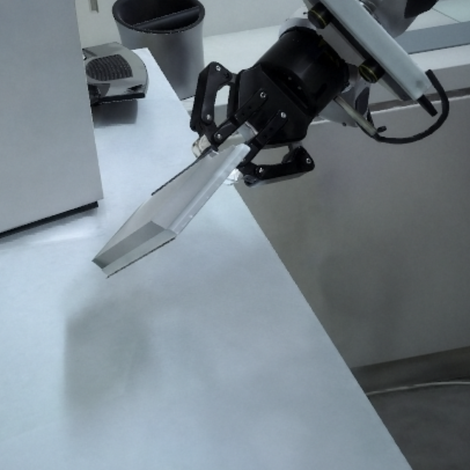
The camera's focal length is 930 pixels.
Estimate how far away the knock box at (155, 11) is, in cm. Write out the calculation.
Real size ≈ 17.0 cm
Opposite edges: (112, 11), (204, 11)
Size in pixels = 204 - 112 = 92 px
Depth = focal length * real size / size in pixels = 930 * 17.0 / 92 = 171.8 cm
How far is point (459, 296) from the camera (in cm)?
190.2
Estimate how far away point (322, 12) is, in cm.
76.1
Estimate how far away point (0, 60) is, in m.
0.919
